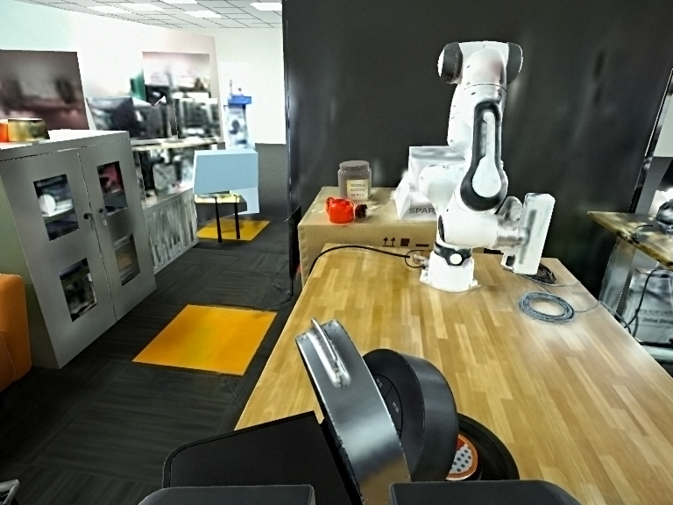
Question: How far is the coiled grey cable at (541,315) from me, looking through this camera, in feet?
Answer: 3.6 ft

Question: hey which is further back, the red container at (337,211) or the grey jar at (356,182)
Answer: the grey jar

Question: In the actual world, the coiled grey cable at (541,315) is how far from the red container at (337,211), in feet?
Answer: 2.8 ft

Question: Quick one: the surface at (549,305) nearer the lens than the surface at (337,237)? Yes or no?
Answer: yes

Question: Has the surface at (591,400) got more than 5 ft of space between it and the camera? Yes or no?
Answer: no

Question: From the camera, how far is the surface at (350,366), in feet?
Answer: 0.8 ft

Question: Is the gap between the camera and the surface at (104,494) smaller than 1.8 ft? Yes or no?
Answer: no

